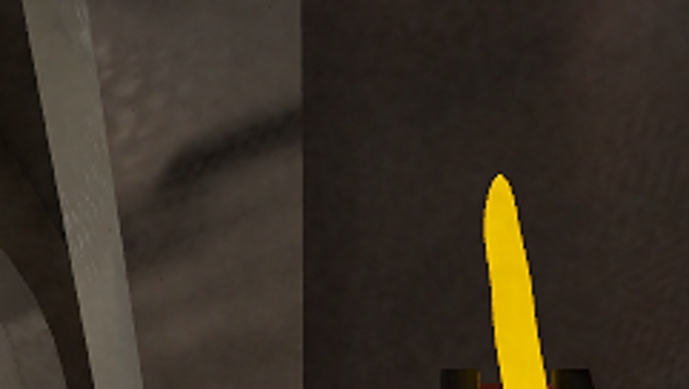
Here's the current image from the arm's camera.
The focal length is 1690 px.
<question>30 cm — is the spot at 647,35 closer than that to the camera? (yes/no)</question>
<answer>no</answer>
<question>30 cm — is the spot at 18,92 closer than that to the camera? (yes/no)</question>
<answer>no</answer>
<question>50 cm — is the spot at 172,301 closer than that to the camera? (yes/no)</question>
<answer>yes</answer>
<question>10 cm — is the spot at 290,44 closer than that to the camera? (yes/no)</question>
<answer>no</answer>
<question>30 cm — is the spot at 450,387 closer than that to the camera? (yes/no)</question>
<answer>yes</answer>
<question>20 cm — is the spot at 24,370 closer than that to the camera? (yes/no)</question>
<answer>no</answer>
